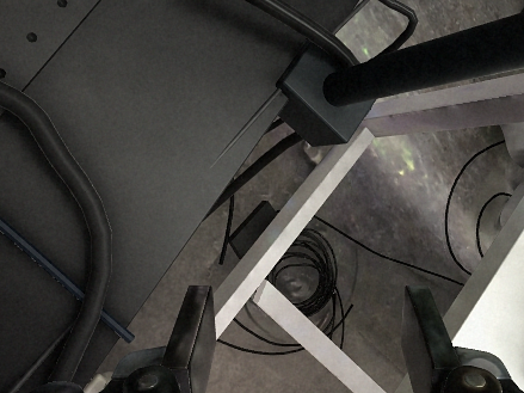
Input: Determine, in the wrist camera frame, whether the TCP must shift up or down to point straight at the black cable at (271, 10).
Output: up
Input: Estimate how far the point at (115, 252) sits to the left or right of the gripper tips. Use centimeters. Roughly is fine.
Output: left by 11 centimetres
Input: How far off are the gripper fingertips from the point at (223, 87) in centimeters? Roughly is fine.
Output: approximately 22 centimetres
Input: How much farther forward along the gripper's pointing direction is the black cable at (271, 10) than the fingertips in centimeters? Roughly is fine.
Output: approximately 20 centimetres
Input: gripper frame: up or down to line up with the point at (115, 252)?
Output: down
